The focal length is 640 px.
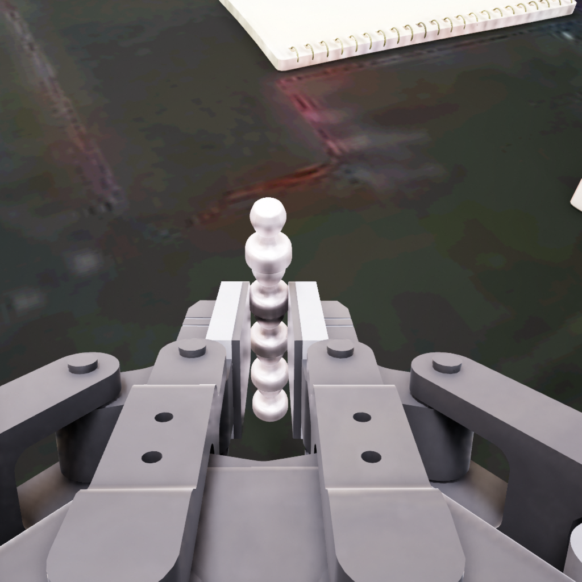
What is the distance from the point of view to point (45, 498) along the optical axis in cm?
10.7

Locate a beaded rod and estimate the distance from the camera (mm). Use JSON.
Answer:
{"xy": [271, 242], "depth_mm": 142}

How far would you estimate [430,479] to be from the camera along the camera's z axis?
4.43 inches

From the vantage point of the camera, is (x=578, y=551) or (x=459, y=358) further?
(x=459, y=358)

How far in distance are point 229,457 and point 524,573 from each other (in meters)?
0.04

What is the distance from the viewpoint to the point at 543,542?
3.67 inches

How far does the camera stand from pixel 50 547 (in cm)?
7.2

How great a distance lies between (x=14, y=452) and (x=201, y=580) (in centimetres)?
4.1

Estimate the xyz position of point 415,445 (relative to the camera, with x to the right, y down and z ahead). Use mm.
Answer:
(16, 19, 80)

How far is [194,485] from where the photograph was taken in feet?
0.24

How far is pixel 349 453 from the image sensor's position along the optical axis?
7.8 cm

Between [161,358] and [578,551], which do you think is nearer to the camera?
[578,551]

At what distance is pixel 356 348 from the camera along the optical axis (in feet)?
0.39

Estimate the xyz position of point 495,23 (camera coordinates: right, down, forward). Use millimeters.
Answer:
(126, -164, 394)

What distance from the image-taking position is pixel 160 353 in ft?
0.38

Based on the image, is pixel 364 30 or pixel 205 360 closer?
pixel 205 360

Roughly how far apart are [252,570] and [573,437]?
50 mm
